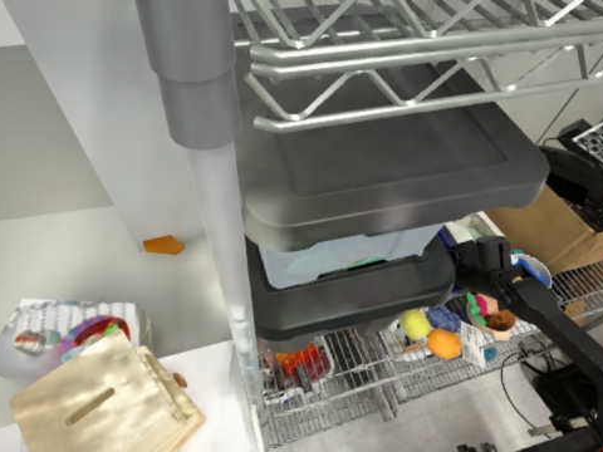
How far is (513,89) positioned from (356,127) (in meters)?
0.323

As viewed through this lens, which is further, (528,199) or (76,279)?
(76,279)

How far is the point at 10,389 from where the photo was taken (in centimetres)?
144.8

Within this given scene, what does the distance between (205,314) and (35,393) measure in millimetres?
1207

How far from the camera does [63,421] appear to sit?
0.488m

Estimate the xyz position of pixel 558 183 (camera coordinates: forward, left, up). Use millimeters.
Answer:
(978, -698, 114)

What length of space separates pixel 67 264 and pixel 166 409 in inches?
64.78

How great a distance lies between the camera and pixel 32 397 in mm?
503

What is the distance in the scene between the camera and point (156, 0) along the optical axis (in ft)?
0.393

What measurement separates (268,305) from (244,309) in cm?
32.2

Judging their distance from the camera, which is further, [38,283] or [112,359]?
[38,283]

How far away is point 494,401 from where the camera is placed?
1.548 m

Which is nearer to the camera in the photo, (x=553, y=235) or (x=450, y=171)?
(x=450, y=171)

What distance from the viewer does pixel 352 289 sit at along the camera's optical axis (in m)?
0.678

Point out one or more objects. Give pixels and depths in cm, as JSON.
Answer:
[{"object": "wooden box", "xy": [118, 378], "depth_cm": 52.6}]

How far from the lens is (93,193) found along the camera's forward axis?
6.887 feet

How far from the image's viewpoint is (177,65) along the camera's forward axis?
13.6cm

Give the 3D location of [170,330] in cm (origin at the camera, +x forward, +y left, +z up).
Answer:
(163.8, 60.5, -48.4)
